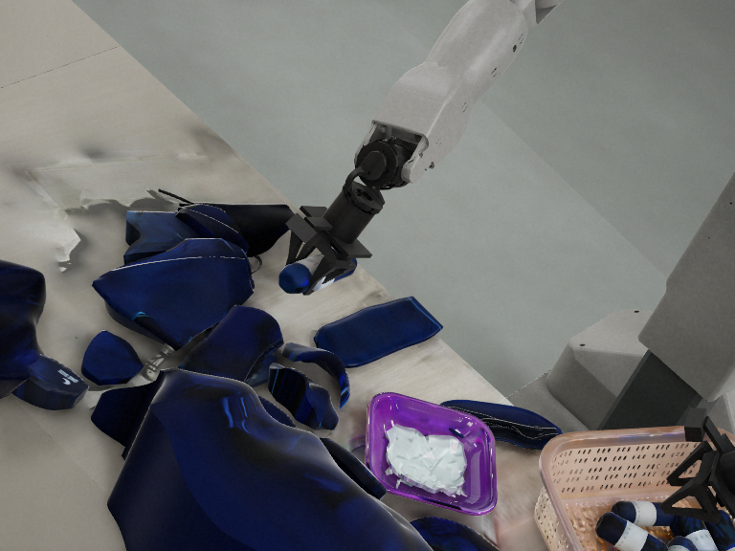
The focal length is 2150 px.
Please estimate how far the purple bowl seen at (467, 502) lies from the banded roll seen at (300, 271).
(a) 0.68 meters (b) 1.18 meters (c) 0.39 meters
(c)
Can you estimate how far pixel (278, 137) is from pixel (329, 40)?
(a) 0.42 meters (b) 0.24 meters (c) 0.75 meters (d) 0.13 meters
(a)
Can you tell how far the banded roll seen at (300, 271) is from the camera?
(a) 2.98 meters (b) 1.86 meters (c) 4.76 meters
(a)
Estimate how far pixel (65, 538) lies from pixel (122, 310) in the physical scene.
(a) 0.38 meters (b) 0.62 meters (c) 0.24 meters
(a)
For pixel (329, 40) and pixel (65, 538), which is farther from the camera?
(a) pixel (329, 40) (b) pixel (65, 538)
(a)
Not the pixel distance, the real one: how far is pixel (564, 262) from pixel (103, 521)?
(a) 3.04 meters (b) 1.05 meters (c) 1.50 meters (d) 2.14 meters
(d)
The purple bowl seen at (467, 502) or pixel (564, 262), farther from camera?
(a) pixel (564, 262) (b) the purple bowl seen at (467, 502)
(a)
